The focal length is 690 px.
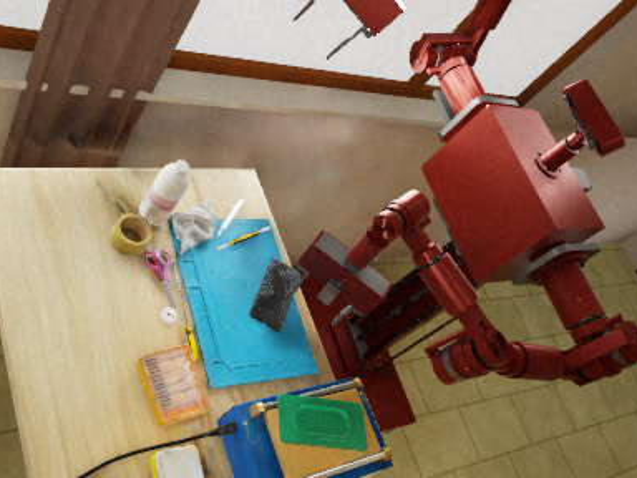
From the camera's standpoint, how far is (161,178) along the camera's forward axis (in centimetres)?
123.7

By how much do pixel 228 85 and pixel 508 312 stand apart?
2.037 metres

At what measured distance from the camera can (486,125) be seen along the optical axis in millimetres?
1440

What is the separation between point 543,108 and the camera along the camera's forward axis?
7.223 feet

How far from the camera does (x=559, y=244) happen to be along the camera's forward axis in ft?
4.566

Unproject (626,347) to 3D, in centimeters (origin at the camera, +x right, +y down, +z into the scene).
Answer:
(55.8, 19.8, 127.3)

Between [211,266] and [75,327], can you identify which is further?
[211,266]

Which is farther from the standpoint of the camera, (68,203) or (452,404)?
(452,404)

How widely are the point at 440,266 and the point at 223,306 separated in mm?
436

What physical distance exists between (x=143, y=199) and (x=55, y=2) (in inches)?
15.67

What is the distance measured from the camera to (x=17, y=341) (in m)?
1.074

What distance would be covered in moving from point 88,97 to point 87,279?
15.78 inches

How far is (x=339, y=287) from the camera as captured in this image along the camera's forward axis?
1.259 metres

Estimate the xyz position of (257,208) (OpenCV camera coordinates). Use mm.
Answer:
(-134, -68, 1505)

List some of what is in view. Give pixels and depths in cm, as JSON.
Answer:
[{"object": "black phone", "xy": [269, 301], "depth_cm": 137.9}, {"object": "blue separator machine", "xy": [243, 422], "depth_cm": 111.1}, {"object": "rag", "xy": [191, 233], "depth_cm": 135.0}, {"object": "blue silicone mat", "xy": [246, 341], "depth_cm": 130.3}, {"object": "orange container", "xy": [160, 375], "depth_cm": 114.1}]

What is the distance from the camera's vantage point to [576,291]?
53.14 inches

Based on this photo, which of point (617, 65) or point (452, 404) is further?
point (452, 404)

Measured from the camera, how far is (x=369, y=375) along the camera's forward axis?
2190 mm
